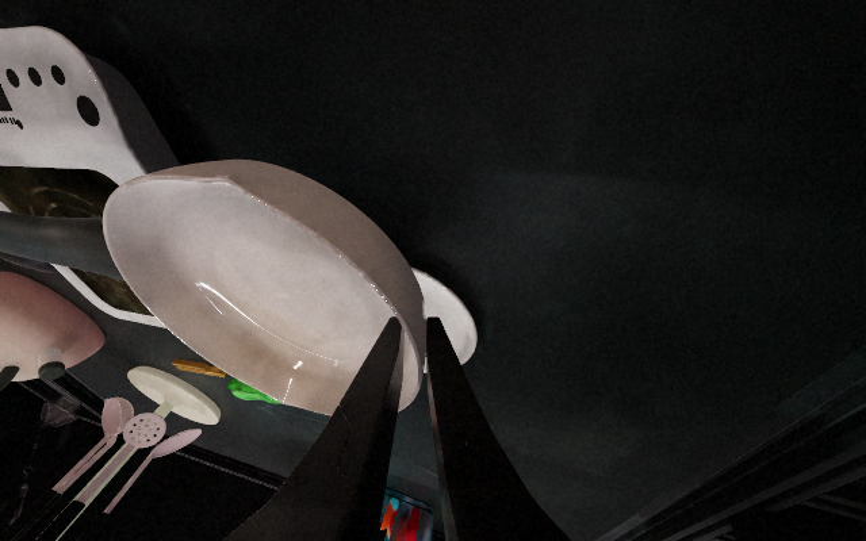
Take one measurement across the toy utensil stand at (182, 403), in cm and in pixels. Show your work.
True size ≈ 13.0 cm
Edge pixels: (127, 376), (218, 421)
Size in pixels = √((218 − 127)² + (421 − 376)²) = 102 px
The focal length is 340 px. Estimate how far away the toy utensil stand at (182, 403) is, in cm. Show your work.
Distance = focal length × true size ÷ size in pixels = 340 × 13.0 ÷ 102 = 43.3 cm
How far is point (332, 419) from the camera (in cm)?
7.9
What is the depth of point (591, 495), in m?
0.311
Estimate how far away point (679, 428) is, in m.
0.213
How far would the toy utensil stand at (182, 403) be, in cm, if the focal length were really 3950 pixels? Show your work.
Distance = focal length × true size ÷ size in pixels = 3950 × 13.0 ÷ 102 = 503.4 cm
